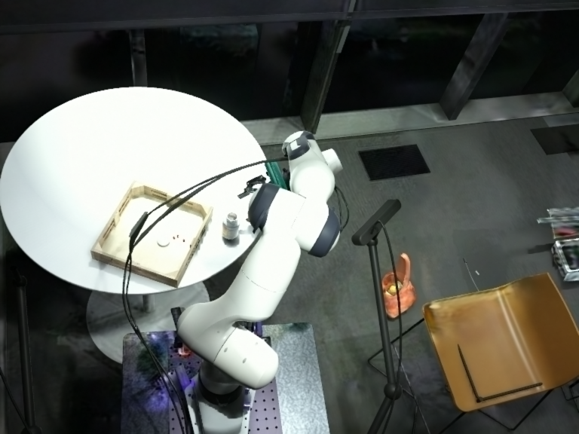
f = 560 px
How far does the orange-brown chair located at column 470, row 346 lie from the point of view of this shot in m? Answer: 2.16 m
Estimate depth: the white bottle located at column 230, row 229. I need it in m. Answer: 1.80 m
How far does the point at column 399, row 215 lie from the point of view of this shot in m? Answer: 3.37 m
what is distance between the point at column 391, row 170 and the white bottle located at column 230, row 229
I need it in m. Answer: 1.98 m
